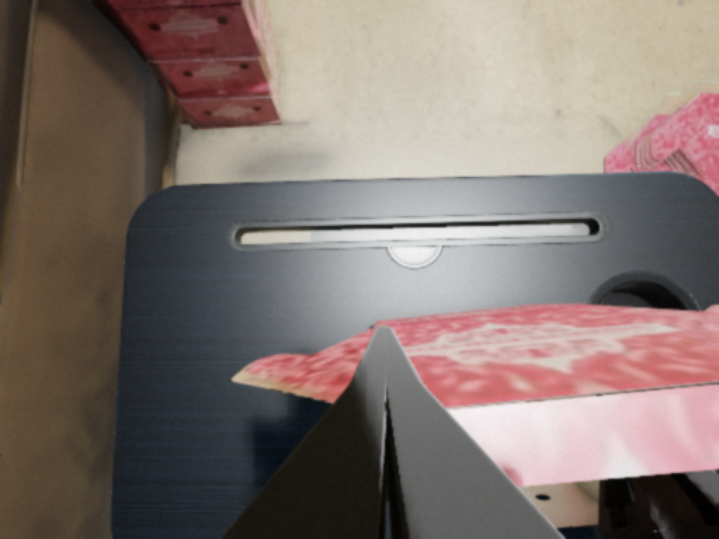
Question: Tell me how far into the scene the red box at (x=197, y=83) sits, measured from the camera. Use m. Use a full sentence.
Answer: The z-distance from the camera to the red box at (x=197, y=83) is 0.513 m.

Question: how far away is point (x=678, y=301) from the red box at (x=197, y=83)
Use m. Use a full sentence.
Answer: As the crow flies, the red box at (x=197, y=83) to point (x=678, y=301) is 0.617 m.

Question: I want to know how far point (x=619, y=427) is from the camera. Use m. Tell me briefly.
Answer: The picture puts point (x=619, y=427) at a depth of 0.101 m.

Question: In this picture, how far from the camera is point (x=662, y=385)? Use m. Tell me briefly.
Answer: The camera sees point (x=662, y=385) at a depth of 0.104 m.

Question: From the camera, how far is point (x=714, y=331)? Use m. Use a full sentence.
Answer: Seen from the camera, point (x=714, y=331) lies at a depth of 0.149 m.

